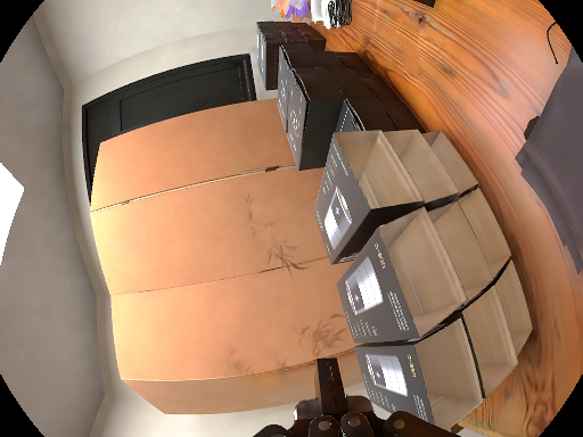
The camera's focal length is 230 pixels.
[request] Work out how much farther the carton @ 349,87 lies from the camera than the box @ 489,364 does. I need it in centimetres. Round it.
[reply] 17 centimeters.
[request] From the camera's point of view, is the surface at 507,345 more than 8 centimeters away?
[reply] Yes.
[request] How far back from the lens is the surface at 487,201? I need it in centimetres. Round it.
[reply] 22 centimeters.
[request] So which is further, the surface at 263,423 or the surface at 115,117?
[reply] The surface at 115,117.
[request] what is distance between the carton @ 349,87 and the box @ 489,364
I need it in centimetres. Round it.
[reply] 45 centimeters.
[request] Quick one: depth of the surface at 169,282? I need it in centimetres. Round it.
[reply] 86 centimeters.
